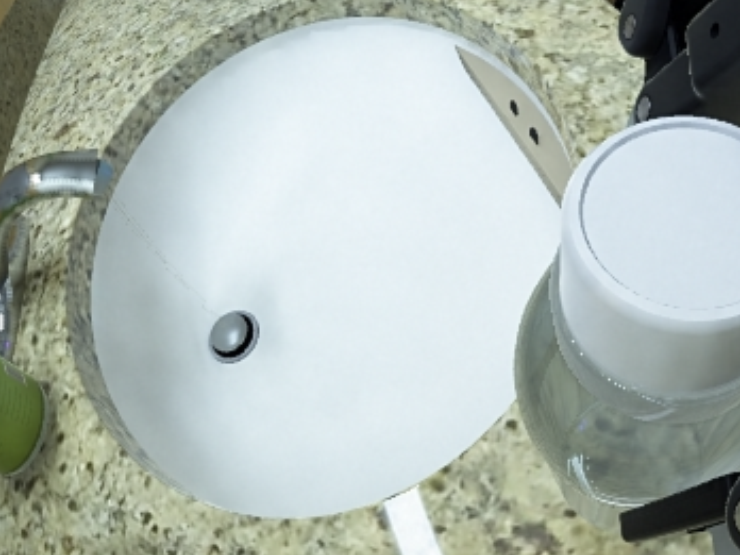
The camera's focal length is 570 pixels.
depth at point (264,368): 45.4 centimetres
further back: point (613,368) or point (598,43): Point (598,43)
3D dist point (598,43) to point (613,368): 31.8 centimetres
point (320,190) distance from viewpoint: 51.6 centimetres
